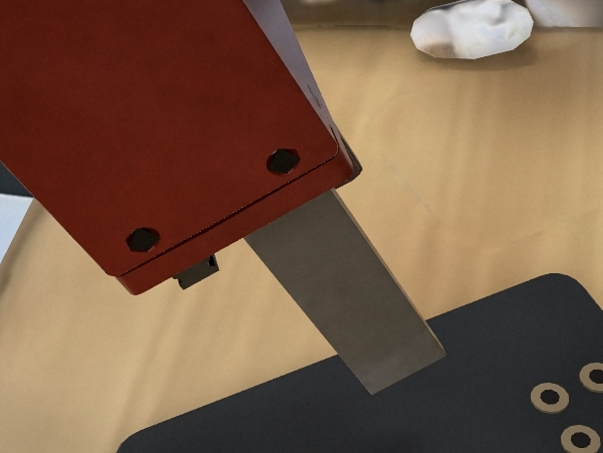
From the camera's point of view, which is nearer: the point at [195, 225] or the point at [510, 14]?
The point at [195, 225]

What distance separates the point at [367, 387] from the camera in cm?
~32.8 centimetres

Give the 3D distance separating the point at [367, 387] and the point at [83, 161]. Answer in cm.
~14.1 centimetres

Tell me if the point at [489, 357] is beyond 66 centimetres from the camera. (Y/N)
N

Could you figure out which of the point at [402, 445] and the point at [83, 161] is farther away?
The point at [402, 445]

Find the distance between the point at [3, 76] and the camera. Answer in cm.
~19.0 centimetres

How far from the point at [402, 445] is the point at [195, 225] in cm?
~23.2 centimetres

